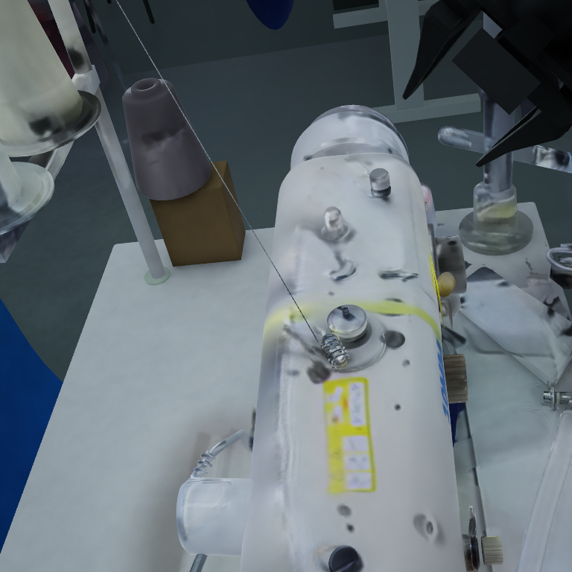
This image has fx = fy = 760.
**From where this photo was taken, how far away is the thread stand at (88,88)? Round it. Say it as you would aloud.**
seventy-seven centimetres

**Length of the straight line joining the white flat slab at (526,336) and the white flat strip at (544,504)? Round it. Say it as you would aloud.**
nineteen centimetres

**which one is more distant the surface at (208,173) or the sewing machine tension knob at (493,555)**
the surface at (208,173)

**Does the camera see the white flat strip at (544,504) at a greater distance than the white sewing machine at (362,280)?**
yes

**What is the distance between the surface at (29,404) and the surface at (208,173), measured point to point? Round it. Say it as you would aloud.**
forty-nine centimetres

